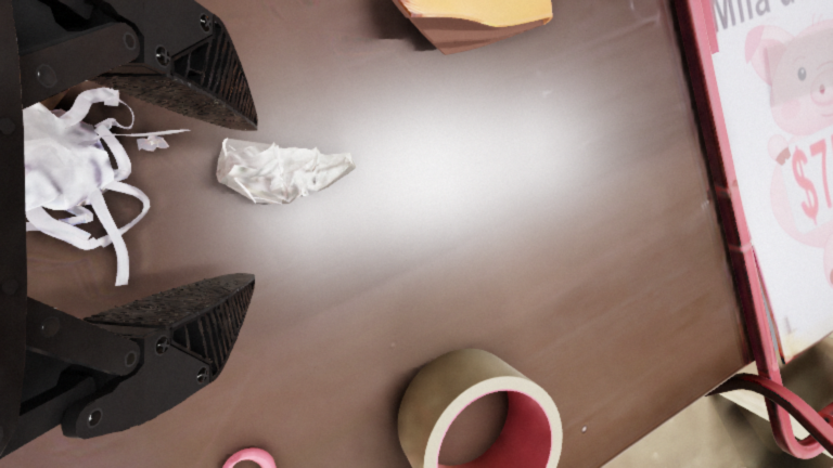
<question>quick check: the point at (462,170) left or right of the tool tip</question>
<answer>right</answer>
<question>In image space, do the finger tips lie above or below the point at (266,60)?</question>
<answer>Below</answer>
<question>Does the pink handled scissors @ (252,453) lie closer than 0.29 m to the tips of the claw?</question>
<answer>Yes</answer>
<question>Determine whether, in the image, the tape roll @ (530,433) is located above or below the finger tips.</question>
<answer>Below</answer>
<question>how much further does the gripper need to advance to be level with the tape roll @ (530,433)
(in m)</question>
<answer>0.098</answer>
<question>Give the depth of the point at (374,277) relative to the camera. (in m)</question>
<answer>0.274</answer>
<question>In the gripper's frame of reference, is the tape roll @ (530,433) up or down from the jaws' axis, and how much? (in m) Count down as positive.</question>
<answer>0.152</answer>
